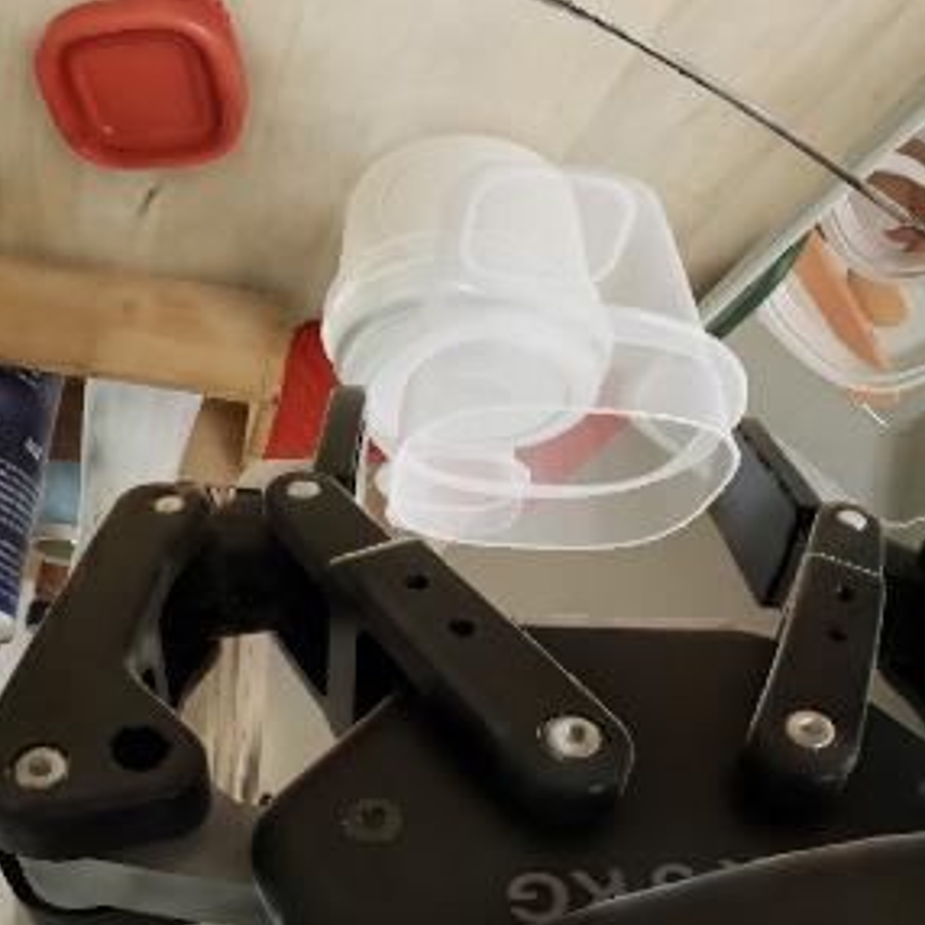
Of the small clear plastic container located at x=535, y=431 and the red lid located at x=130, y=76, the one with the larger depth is the red lid.
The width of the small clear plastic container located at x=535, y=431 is 2.3 inches.
